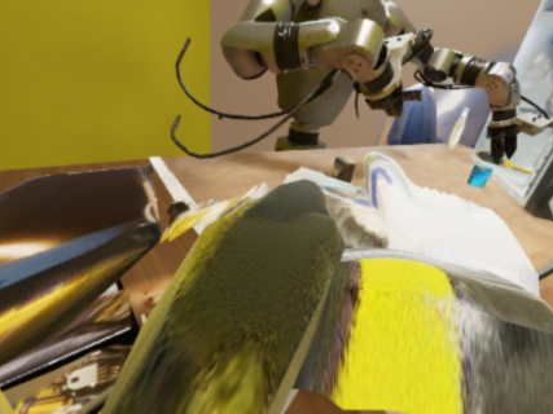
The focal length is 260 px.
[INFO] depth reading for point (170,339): 6.5 cm.
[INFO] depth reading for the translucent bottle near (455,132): 83.0 cm.
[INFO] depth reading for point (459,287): 8.9 cm.
